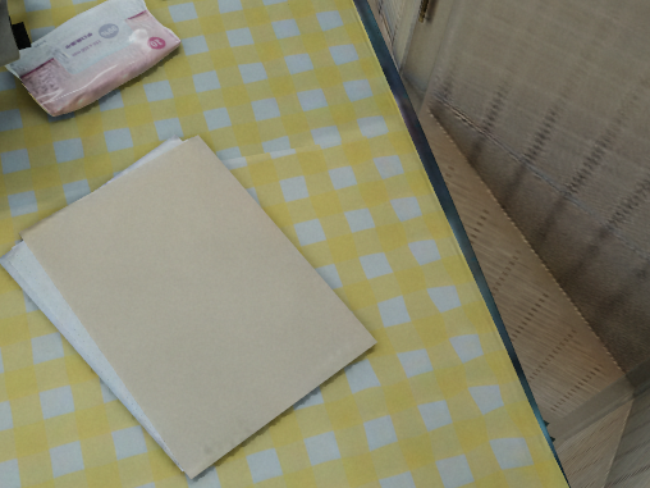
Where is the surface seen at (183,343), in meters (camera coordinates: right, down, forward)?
(-0.134, 0.094, 0.782)

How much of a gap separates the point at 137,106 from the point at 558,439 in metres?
0.97

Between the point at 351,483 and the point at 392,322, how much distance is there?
0.16 meters

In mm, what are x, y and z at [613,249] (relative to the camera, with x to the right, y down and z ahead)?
(356, 6, 1030)

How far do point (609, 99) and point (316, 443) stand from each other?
453mm

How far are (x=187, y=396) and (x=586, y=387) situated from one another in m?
0.79

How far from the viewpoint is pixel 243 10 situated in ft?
3.24

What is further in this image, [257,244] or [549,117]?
[549,117]

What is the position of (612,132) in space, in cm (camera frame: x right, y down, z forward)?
(30.4, -11.8, 88.2)

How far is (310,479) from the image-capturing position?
0.74 meters

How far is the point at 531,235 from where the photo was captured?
3.588 feet

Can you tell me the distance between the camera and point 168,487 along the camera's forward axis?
72.8 centimetres

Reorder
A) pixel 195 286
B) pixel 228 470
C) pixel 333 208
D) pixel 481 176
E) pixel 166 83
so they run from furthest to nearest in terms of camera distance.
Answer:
pixel 481 176
pixel 166 83
pixel 333 208
pixel 195 286
pixel 228 470

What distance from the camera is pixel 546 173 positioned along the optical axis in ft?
3.23

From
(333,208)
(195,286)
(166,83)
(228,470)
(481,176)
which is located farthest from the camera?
(481,176)

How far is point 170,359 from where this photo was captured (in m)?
0.77

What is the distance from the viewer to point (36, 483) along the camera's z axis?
2.362 ft

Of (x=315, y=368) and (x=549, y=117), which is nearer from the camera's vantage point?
(x=315, y=368)

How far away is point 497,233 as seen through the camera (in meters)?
1.13

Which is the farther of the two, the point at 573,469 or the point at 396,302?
the point at 573,469

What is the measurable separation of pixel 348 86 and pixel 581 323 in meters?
0.51

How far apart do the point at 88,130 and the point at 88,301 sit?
0.21 m

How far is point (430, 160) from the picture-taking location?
2.994ft
